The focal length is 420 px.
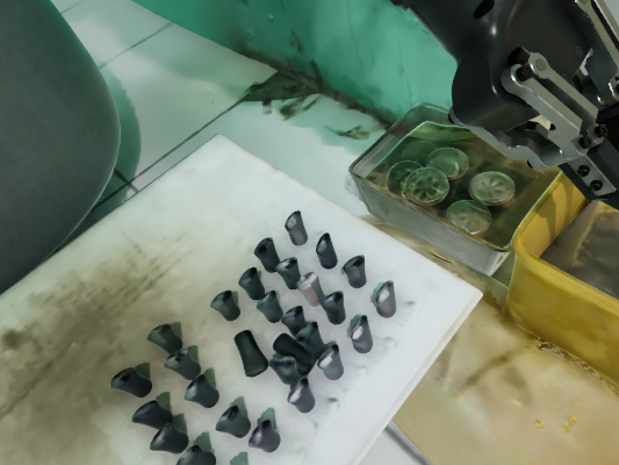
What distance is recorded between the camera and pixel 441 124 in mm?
417

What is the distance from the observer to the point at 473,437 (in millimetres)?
274

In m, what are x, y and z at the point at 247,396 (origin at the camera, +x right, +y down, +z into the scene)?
(-0.032, 0.087, 0.224)

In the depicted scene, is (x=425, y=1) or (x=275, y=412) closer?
(x=425, y=1)

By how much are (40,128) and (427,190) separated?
33.5 centimetres

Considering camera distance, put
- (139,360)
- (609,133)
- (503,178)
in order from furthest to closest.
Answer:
(503,178) > (139,360) > (609,133)

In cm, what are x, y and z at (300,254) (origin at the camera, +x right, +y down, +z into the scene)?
(-0.6, 1.4, 26.8)

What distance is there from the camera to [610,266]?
285 millimetres

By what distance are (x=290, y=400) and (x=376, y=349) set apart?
5.5cm

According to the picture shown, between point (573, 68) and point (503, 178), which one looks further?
point (503, 178)

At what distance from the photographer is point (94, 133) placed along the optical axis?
422mm

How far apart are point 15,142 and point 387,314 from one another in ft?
1.07

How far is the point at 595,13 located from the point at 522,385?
0.22 meters

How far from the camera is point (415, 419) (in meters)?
0.30

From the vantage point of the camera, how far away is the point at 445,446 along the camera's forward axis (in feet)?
0.92

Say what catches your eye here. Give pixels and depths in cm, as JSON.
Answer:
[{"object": "round patterned disc", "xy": [427, 180], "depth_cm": 36.7}, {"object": "small black cylinder", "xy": [295, 223], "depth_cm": 25.4}]

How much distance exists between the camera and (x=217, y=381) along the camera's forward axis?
0.23m

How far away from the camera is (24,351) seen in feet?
0.87
